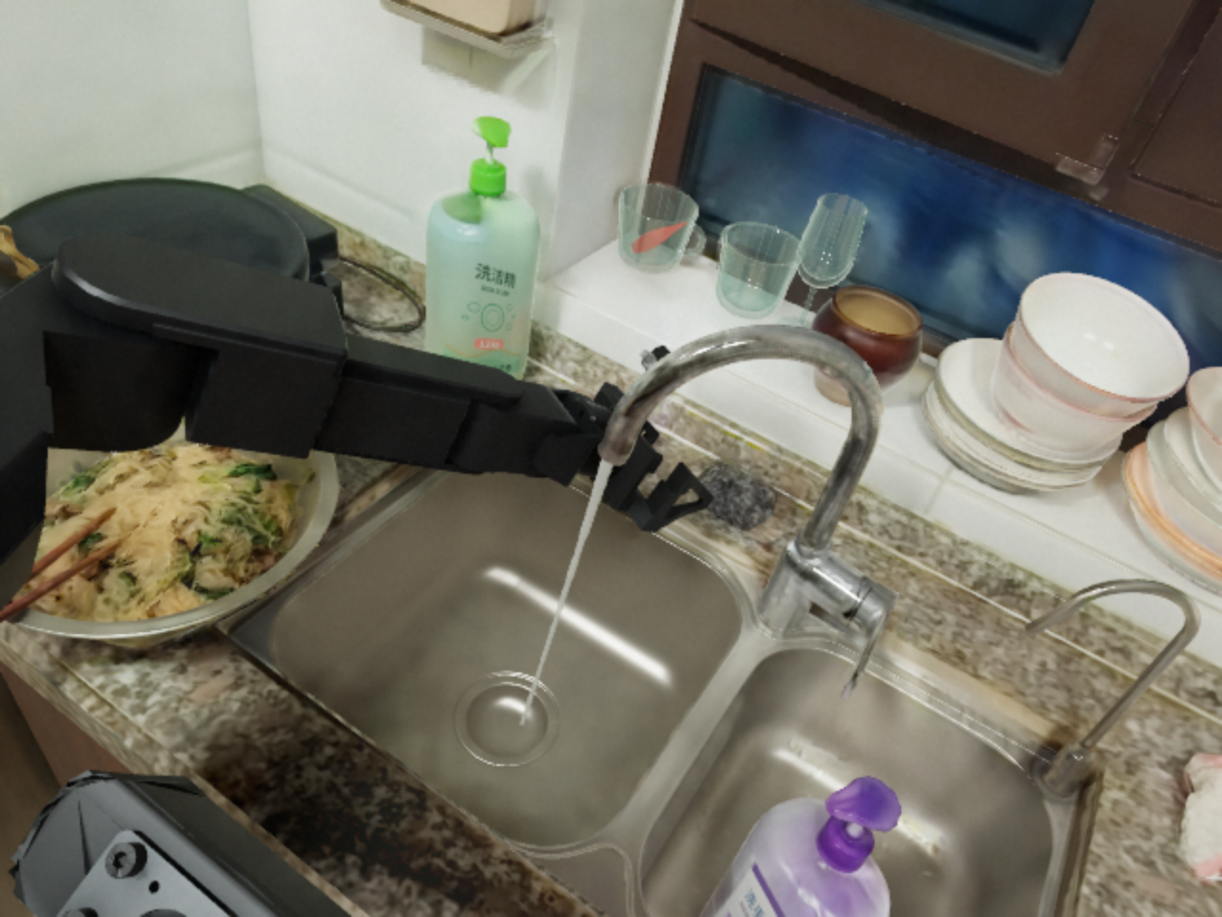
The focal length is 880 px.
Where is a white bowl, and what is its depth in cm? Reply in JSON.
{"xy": [1125, 371], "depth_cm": 83.1}
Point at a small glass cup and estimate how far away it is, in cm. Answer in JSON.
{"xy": [762, 268], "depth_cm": 95.2}
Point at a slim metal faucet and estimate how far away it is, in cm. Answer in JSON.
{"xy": [1075, 757], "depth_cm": 74.0}
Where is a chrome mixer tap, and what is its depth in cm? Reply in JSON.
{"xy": [835, 593], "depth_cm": 76.8}
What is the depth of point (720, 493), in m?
0.90
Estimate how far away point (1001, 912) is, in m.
0.74
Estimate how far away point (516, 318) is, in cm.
94.1
